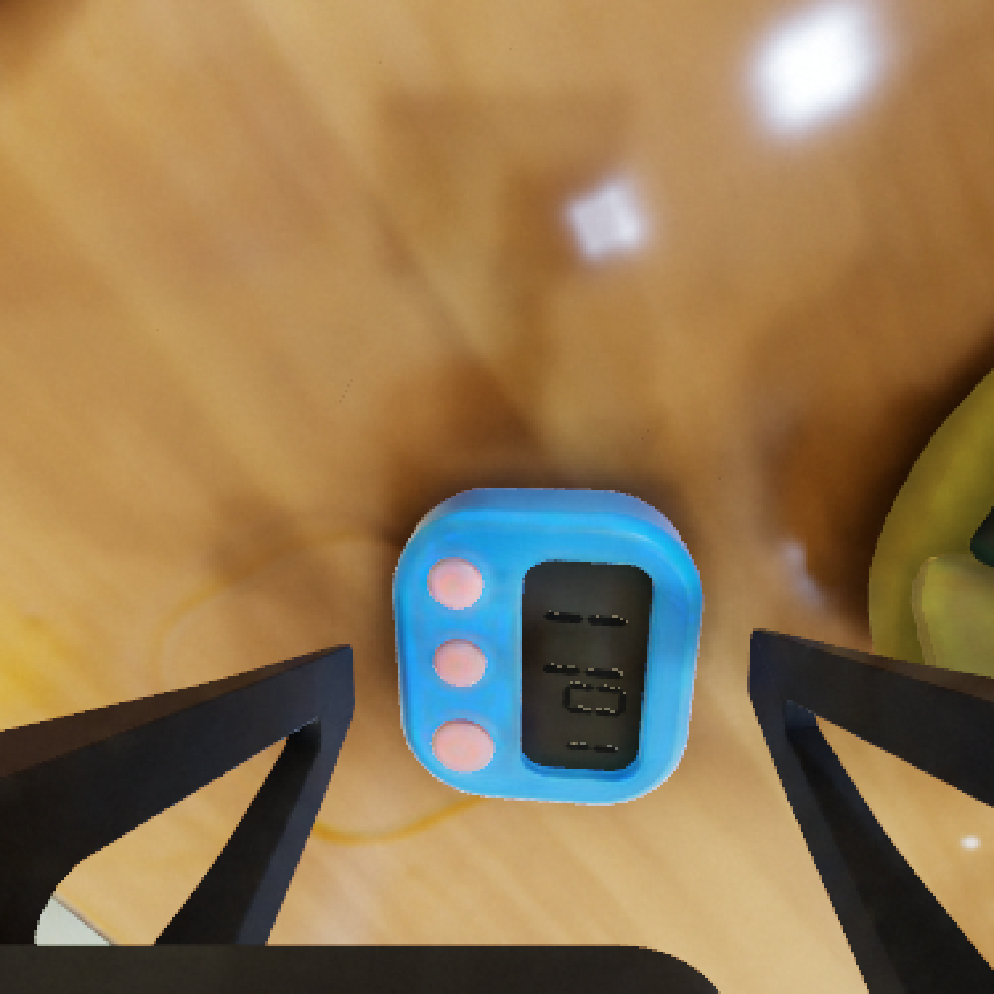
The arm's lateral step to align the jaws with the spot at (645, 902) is 2.6 centimetres right.
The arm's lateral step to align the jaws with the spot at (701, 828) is 3.9 centimetres right.
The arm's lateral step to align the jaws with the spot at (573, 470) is 0.5 centimetres right.
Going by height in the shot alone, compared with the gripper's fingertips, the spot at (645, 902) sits lower.
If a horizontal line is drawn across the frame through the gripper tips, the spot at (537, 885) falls below it.
